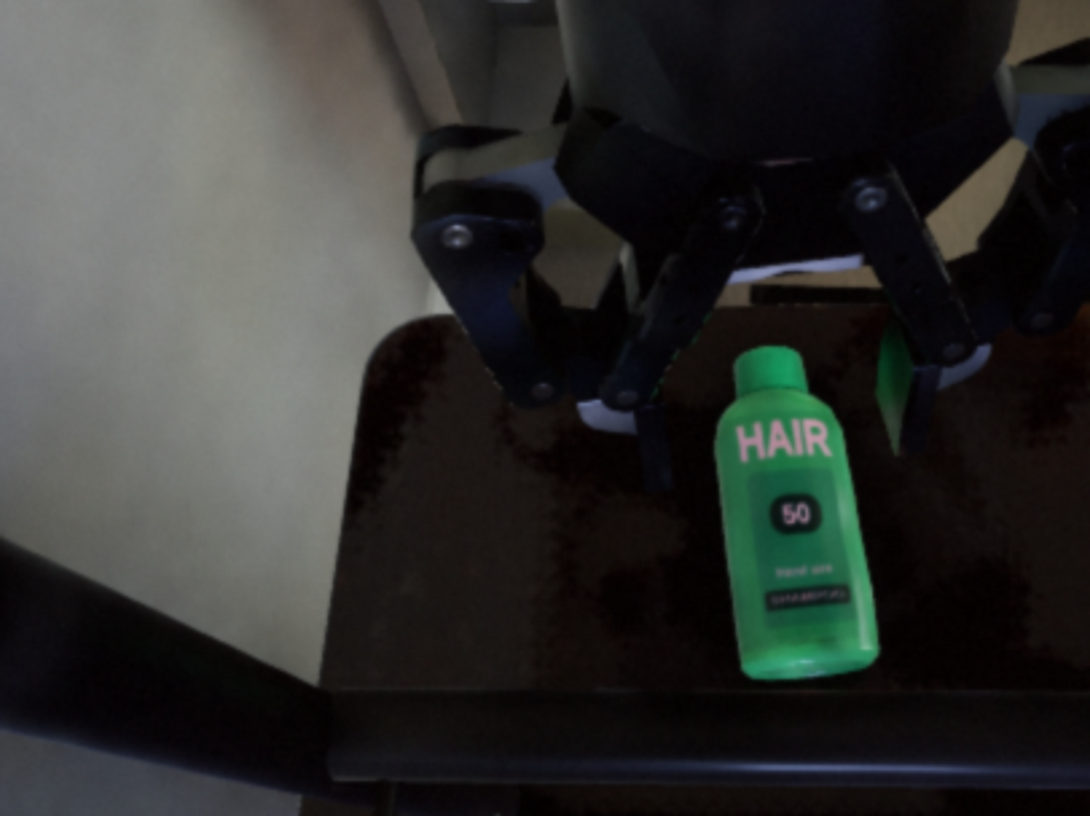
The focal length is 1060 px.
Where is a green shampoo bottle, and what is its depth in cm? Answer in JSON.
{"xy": [771, 578], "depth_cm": 29.8}
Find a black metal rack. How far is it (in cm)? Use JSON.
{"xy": [159, 699], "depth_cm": 11.8}
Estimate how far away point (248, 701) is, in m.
0.138
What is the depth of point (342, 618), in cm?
32.7
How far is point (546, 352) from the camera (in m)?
0.221
